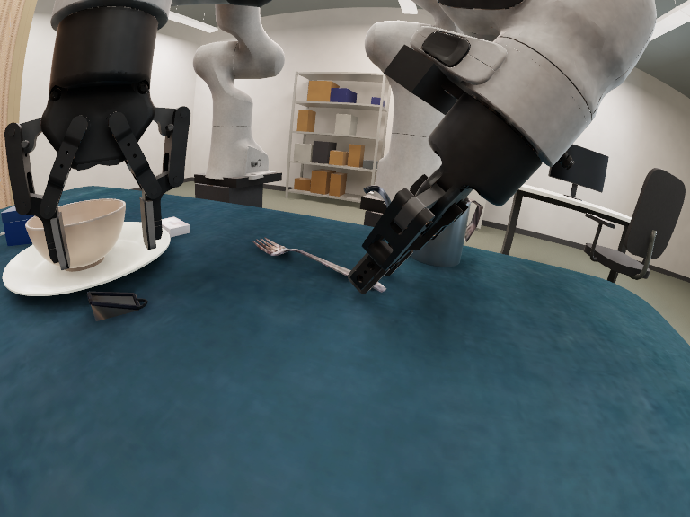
[request] Let me know how far beyond pixel (270,499) the small dark-framed wedge near (101,311) sits along the viewing direction.
(A) 8.0 centimeters (B) 16.6 centimeters
[reply] A
[request] hey which is further back, the silver fork near (279,251) or pixel (531,2)
(A) the silver fork near (279,251) (B) pixel (531,2)
[reply] A
[request] Based on this photo, what's the distance between the small dark-framed wedge near (101,311) and the silver fork near (279,251)?
(A) 11.7 centimeters (B) 19.7 centimeters
[reply] B
[request] Of the two, pixel (573,12) and pixel (458,82), which one is farther back?
(A) pixel (573,12) (B) pixel (458,82)
[reply] B
